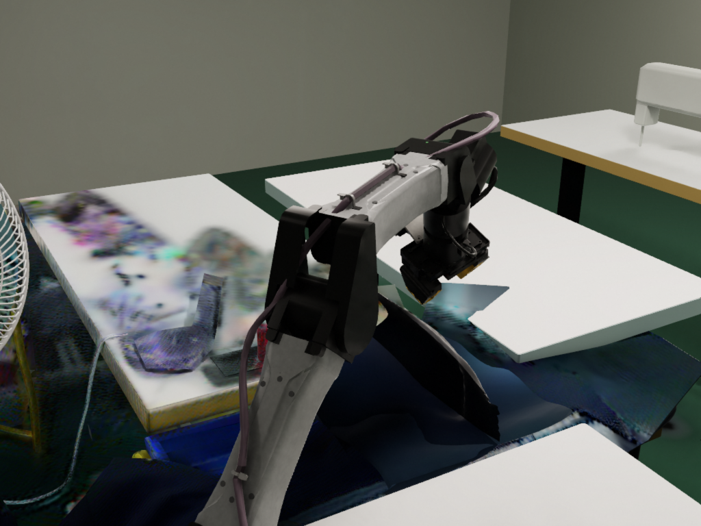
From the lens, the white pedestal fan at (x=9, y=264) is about one hundred thirty-four centimetres away.
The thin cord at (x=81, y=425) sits one hundred forty-eight centimetres from the camera.
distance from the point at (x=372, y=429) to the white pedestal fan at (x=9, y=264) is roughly seventy-one centimetres
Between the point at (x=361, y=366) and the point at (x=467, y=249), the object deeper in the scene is the point at (x=361, y=366).
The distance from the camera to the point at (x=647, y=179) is two hundred twenty-three centimetres.
